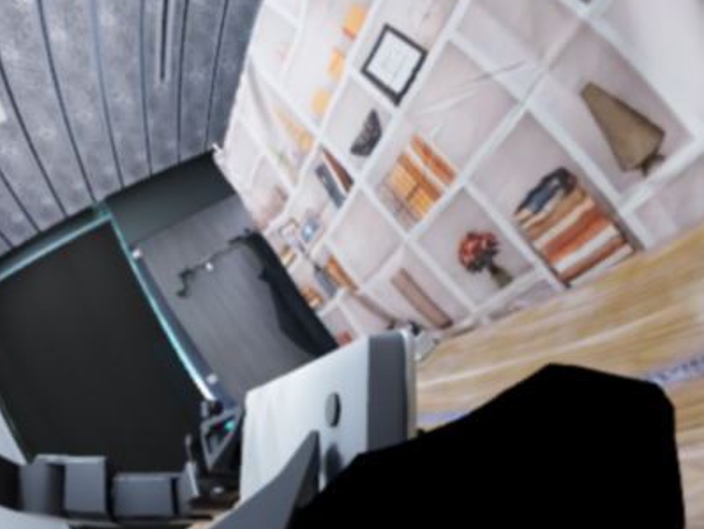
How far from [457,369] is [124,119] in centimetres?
184.4

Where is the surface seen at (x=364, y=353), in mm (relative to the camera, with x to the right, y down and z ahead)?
(4, 26, 108)

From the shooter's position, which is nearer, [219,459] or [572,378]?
[572,378]

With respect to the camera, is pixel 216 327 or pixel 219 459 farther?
pixel 216 327

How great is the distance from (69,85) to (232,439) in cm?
158.6

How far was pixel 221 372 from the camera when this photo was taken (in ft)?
6.100

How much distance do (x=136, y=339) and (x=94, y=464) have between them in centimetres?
150.1

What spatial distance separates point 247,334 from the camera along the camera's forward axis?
199.6 cm

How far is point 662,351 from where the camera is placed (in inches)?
9.05

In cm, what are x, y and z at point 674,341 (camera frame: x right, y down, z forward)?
(26.5, 6.9, 22.5)

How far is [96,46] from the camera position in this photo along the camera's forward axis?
1072 mm

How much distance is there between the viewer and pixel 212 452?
1.221 feet

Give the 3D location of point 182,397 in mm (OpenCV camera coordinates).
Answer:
(-857, 689, 1703)

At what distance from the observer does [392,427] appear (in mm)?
98

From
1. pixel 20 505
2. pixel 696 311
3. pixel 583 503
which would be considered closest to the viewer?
pixel 583 503

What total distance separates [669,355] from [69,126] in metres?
2.016

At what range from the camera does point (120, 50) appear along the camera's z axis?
1177 mm

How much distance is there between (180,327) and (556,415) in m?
2.083

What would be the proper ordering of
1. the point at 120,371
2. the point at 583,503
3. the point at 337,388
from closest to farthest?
1. the point at 583,503
2. the point at 337,388
3. the point at 120,371

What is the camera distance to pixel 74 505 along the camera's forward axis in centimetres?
36.8

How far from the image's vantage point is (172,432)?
5.332ft

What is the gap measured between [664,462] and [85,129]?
1.994 metres

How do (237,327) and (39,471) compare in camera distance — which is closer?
(39,471)
